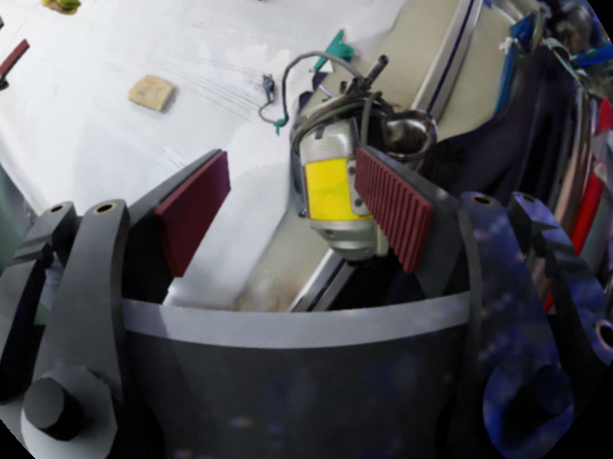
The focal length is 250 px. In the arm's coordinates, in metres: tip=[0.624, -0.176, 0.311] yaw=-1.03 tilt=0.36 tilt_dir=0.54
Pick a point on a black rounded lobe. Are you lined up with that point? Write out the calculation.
Black rounded lobe: pixel (401, 131)
Spot straight below the gripper: (291, 182)
Offset right in the image ≈ 0.091 m
Offset up in the image ≈ 0.035 m
Image right, in the arm's axes = (cos(yaw), sin(yaw)) = (cos(-1.03), sin(-1.03)) = (0.515, -0.857)
Image up, in the arm's axes = (-sin(yaw), cos(yaw)) = (0.857, 0.515)
Move = offset right × image right + offset up × image up = 0.091 × (0.515, -0.857) + 0.035 × (0.857, 0.515) = (0.077, -0.060) m
Target = tip + move = (0.624, -0.176) + (0.077, -0.060) = (0.701, -0.236) m
Length of the move = √(0.077² + (-0.060)²) = 0.098 m
Lined up (within 0.02 m)? 0.098 ≥ 0.02, so no
